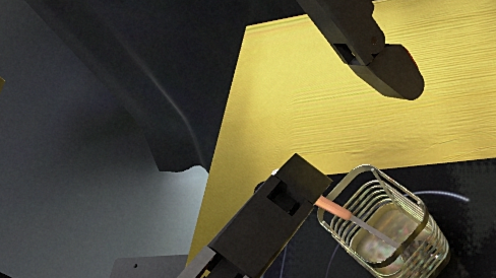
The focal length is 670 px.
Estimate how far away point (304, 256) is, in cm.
75.7
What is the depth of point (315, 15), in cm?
53.5
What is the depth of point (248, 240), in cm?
45.9
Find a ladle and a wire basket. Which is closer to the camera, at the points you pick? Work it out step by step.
Ladle: pixel (322, 204), depth ≈ 64.2 cm
Wire basket: pixel (412, 222), depth ≈ 70.8 cm
Comparison: 64.2 < 70.8
Answer: ladle
